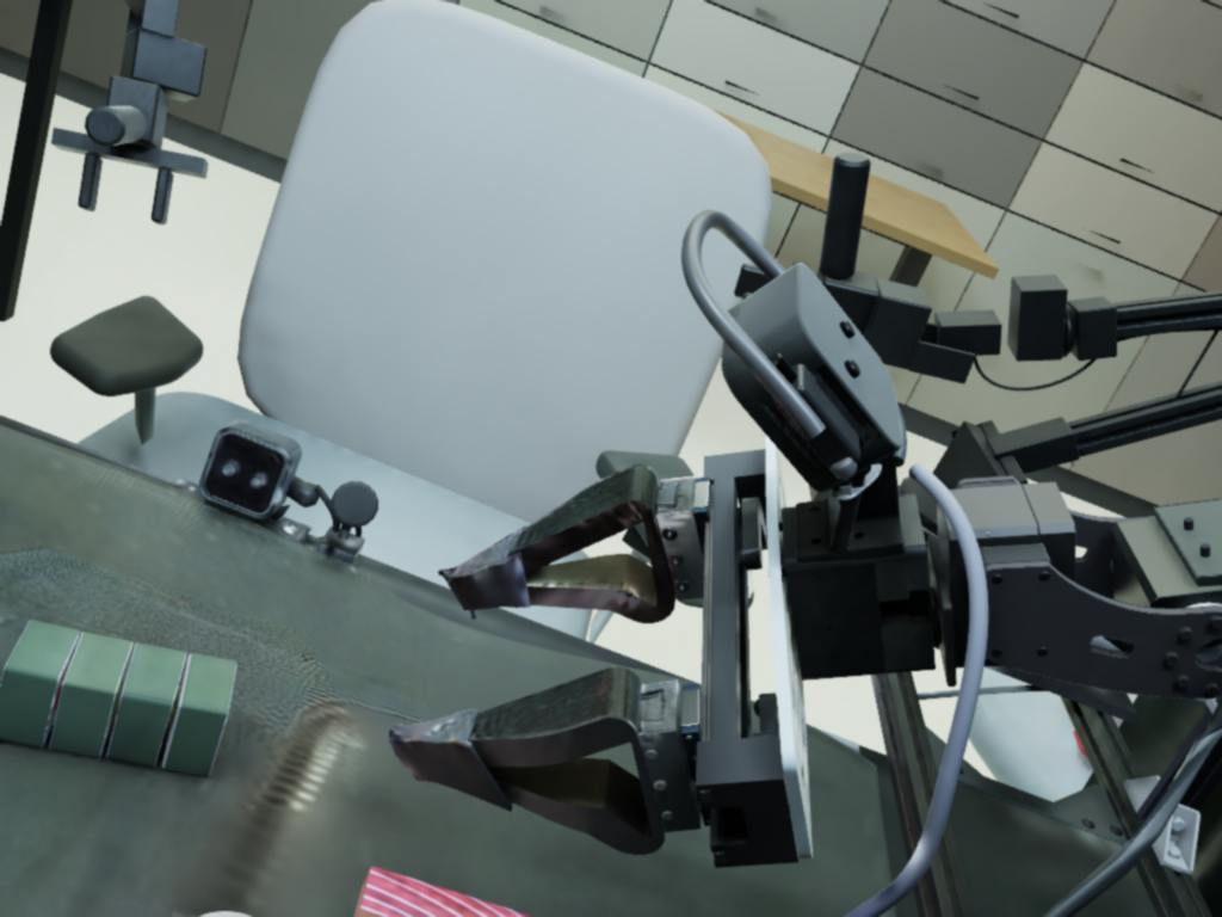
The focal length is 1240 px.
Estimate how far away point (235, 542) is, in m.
0.701
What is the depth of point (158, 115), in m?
0.848
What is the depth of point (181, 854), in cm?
49.6
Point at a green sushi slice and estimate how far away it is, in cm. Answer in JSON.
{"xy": [160, 690], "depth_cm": 51.9}
